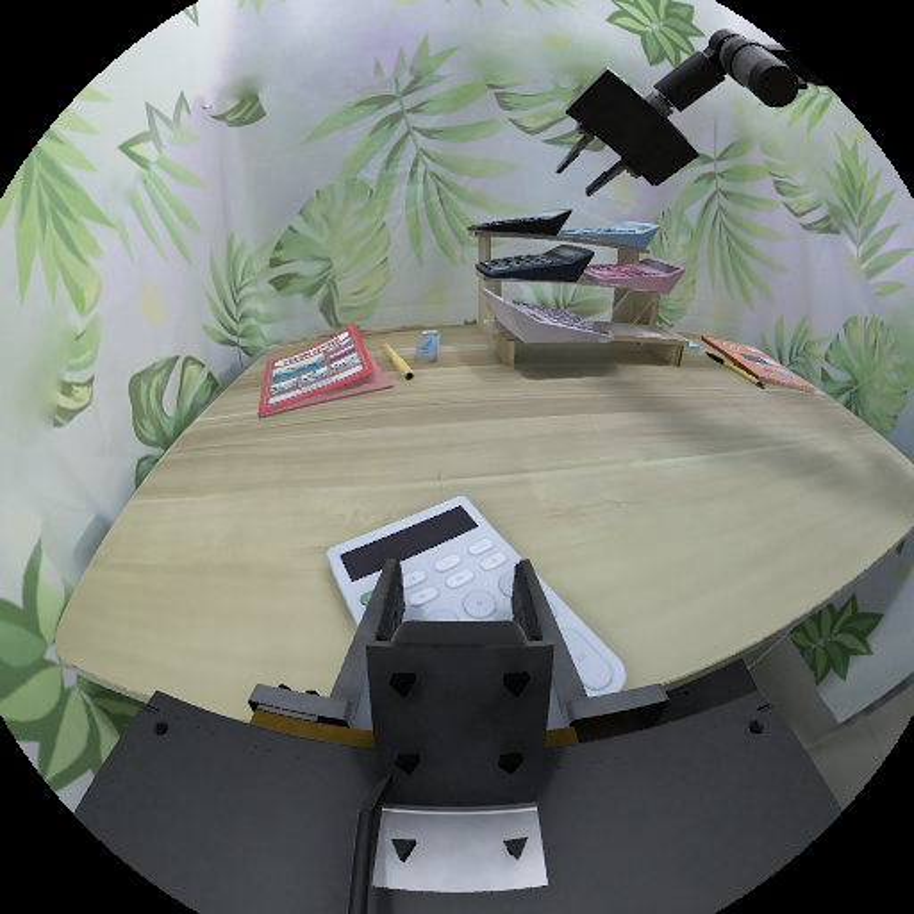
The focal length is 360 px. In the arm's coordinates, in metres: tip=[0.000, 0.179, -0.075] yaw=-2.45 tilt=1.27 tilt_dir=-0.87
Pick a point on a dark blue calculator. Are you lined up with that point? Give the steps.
Dark blue calculator: at (572, 265)
Going straight down, the gripper lands at: (458, 606)
Offset right in the image ≈ 0.144 m
Offset up in the image ≈ 0.365 m
Image right, in the arm's axes = (cos(yaw), sin(yaw)) = (cos(-2.45), sin(-2.45)) = (-0.770, -0.638)
Image up, in the arm's axes = (-sin(yaw), cos(yaw)) = (0.638, -0.770)
Move = offset right × image right + offset up × image up = 0.144 × (-0.770, -0.638) + 0.365 × (0.638, -0.770) = (0.122, -0.373) m
New position = tip + move = (0.000, 0.179) + (0.122, -0.373) = (0.122, -0.194) m
Length of the move = √(0.122² + (-0.373)²) = 0.392 m
Lined up (within 0.02 m)? 0.392 ≥ 0.02, so no
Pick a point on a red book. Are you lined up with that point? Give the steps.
Red book: at (311, 382)
Going straight down, the gripper lands at: (458, 606)
Offset right in the image ≈ -0.171 m
Offset up in the image ≈ 0.282 m
Image right, in the arm's axes = (cos(yaw), sin(yaw)) = (cos(-2.45), sin(-2.45)) = (-0.770, -0.638)
Image up, in the arm's axes = (-sin(yaw), cos(yaw)) = (0.638, -0.770)
Move = offset right × image right + offset up × image up = -0.171 × (-0.770, -0.638) + 0.282 × (0.638, -0.770) = (0.312, -0.108) m
New position = tip + move = (0.000, 0.179) + (0.312, -0.108) = (0.312, 0.071) m
Length of the move = √(0.312² + (-0.108)²) = 0.330 m
Lined up (within 0.02 m)? 0.330 ≥ 0.02, so no
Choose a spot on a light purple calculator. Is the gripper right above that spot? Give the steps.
Light purple calculator: at (518, 318)
Going straight down, the gripper lands at: (458, 606)
Offset right in the image ≈ 0.065 m
Offset up in the image ≈ 0.284 m
Image right, in the arm's axes = (cos(yaw), sin(yaw)) = (cos(-2.45), sin(-2.45)) = (-0.770, -0.638)
Image up, in the arm's axes = (-sin(yaw), cos(yaw)) = (0.638, -0.770)
Move = offset right × image right + offset up × image up = 0.065 × (-0.770, -0.638) + 0.284 × (0.638, -0.770) = (0.131, -0.260) m
New position = tip + move = (0.000, 0.179) + (0.131, -0.260) = (0.131, -0.081) m
Length of the move = √(0.131² + (-0.260)²) = 0.291 m
Lined up (within 0.02 m)? 0.291 ≥ 0.02, so no
